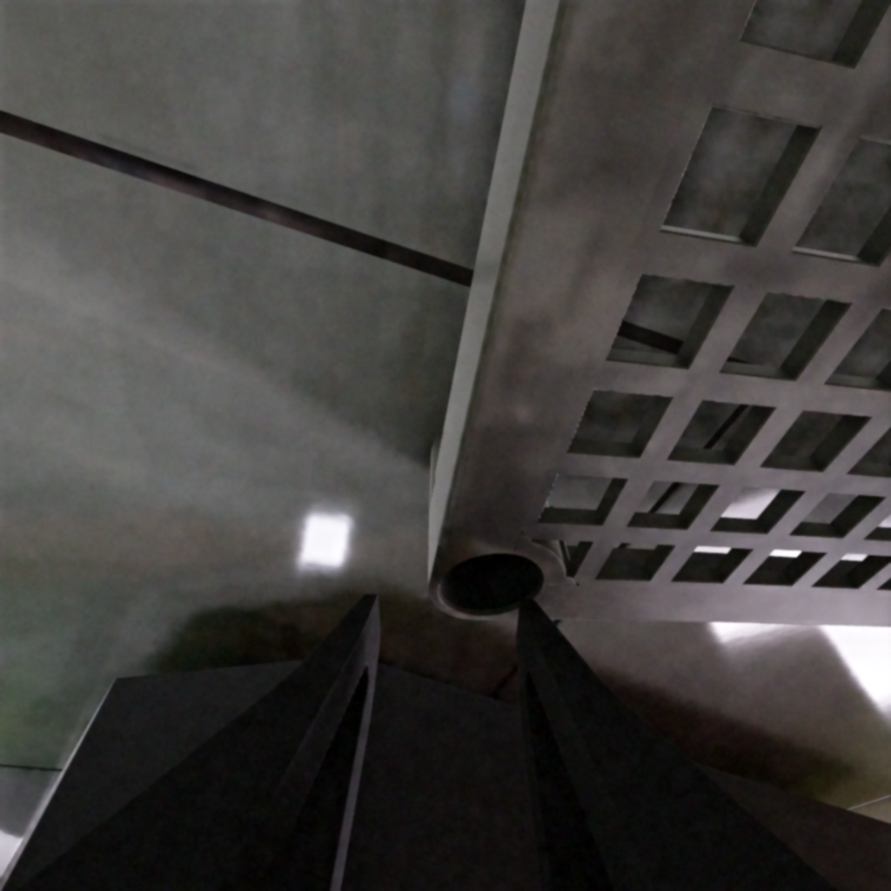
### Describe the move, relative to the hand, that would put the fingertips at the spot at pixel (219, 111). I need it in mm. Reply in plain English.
It's 46 mm left, 103 mm up and 30 mm forward.

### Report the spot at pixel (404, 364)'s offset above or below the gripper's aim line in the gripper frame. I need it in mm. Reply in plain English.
Moving 48 mm up aligns it.

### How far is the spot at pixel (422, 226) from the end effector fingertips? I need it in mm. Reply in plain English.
About 90 mm straight-line.

